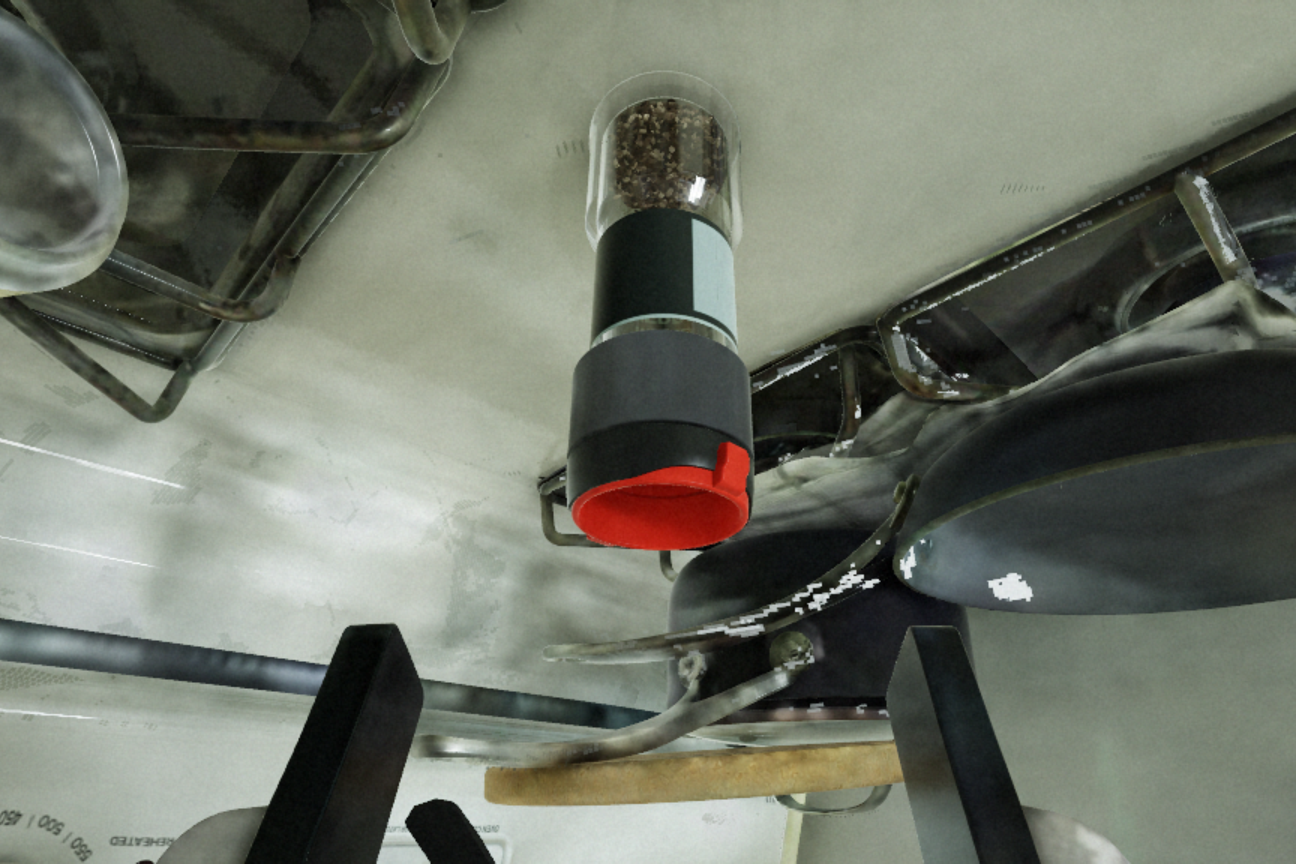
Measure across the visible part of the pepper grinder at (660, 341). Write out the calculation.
True span ≈ 12.2 cm
Edges: (660, 70), (660, 550)
Span in the image = 550 − 70 = 480 px
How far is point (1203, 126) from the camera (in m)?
0.209
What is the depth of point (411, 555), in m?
0.431
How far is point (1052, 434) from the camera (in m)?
0.224
